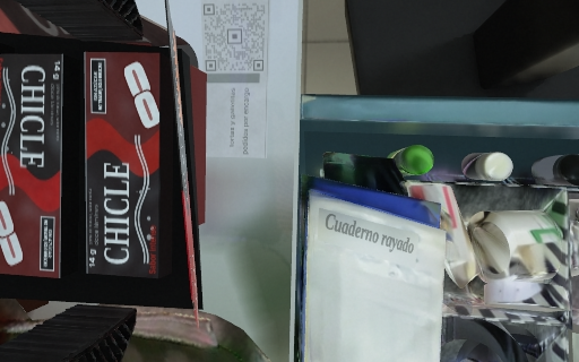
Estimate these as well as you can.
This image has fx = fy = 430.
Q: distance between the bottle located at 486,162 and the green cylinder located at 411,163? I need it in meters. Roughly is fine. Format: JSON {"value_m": 0.06}
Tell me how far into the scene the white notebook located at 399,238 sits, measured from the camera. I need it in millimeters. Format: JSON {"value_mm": 305}
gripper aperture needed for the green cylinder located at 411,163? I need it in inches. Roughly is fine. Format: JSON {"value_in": 1}
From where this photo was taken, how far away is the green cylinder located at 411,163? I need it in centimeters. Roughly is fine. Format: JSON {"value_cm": 32}
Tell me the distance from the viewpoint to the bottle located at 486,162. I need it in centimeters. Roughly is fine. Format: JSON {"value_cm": 32}
